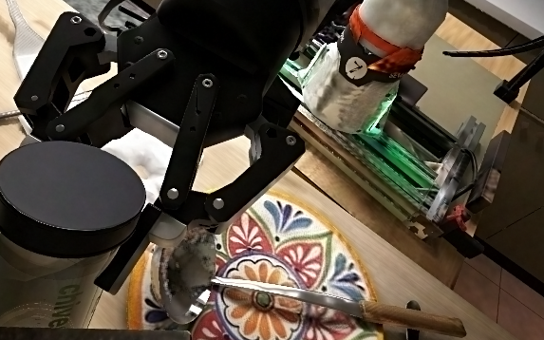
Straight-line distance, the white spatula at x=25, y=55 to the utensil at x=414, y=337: 59.2 cm.
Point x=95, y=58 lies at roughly 18.0 cm from the camera.
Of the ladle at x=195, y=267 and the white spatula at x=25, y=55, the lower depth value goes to the ladle.
